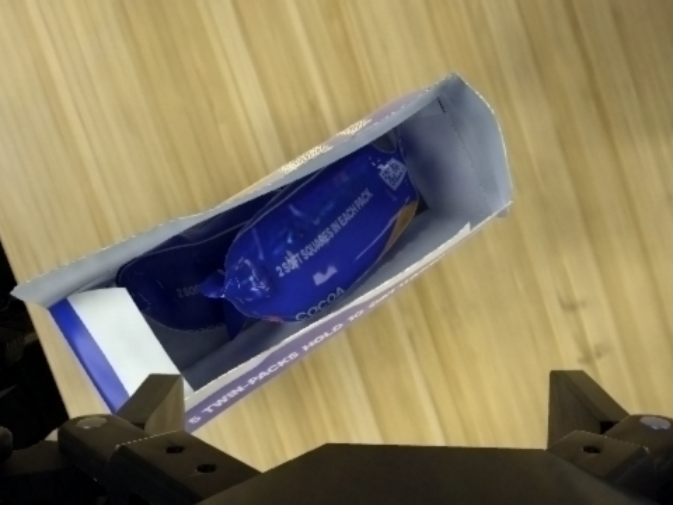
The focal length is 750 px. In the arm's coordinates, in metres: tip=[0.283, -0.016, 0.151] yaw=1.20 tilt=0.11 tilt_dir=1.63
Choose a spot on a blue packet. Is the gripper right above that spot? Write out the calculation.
Blue packet: at (316, 267)
Spot straight below the gripper: (328, 331)
Gap right in the image ≈ 0.000 m
Gap up in the image ≈ 0.019 m
Image right, in the arm's axes = (cos(yaw), sin(yaw)) = (cos(1.20), sin(1.20)) = (0.362, 0.932)
Image up, in the arm's axes = (-sin(yaw), cos(yaw)) = (-0.932, 0.362)
Move = gap right × image right + gap up × image up = 0.000 × (0.362, 0.932) + 0.019 × (-0.932, 0.362) = (-0.018, 0.007) m
Goal = tip + move = (0.283, -0.016) + (-0.018, 0.007) = (0.265, -0.009) m
Distance to move = √((-0.018)² + 0.007²) = 0.019 m
Lined up (within 0.02 m)? 0.019 < 0.02, so yes
